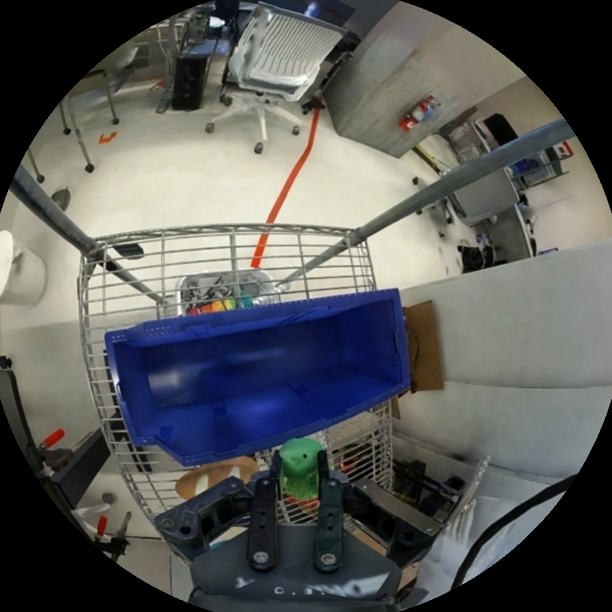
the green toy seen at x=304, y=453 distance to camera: 132 millimetres
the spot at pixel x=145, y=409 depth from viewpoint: 212 millimetres
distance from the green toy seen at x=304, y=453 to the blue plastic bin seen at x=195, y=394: 210 millimetres
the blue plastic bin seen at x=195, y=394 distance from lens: 270 millimetres
